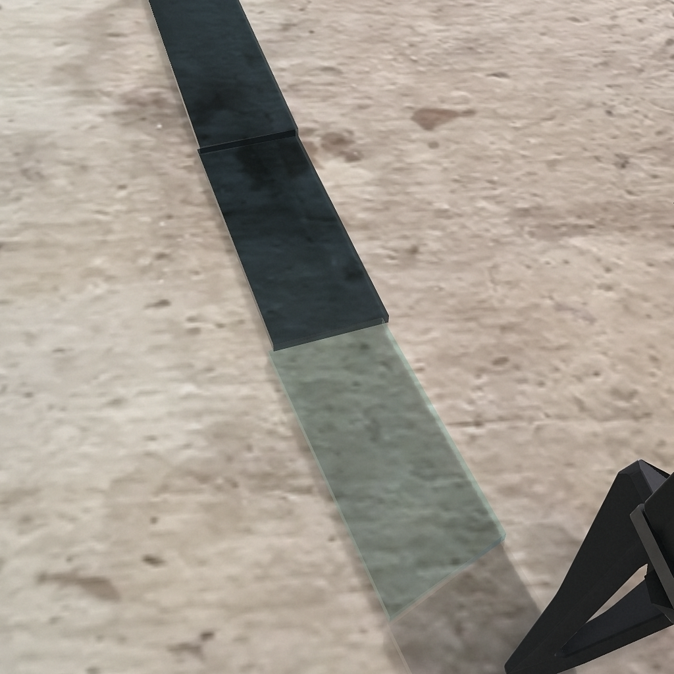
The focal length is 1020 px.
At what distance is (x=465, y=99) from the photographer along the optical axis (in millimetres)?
522

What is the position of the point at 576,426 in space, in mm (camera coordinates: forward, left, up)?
(382, -89, -33)

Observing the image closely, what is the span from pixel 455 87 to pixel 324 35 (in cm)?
8.3

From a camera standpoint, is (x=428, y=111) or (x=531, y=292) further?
(x=428, y=111)

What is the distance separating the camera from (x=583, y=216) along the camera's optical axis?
462 mm

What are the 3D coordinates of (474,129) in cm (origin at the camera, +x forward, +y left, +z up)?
(50.5, -6.8, 10.2)

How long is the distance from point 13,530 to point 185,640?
74 mm

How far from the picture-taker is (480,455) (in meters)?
0.37

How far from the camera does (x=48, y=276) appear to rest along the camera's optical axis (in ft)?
1.42

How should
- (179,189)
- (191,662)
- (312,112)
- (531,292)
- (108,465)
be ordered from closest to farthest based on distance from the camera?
(191,662) < (108,465) < (531,292) < (179,189) < (312,112)

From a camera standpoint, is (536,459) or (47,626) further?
(536,459)

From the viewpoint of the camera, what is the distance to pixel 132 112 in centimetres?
51.0

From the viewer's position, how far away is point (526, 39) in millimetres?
560

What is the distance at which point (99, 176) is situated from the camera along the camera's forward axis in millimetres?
477

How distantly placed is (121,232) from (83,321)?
0.179 feet

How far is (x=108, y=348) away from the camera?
1.328ft
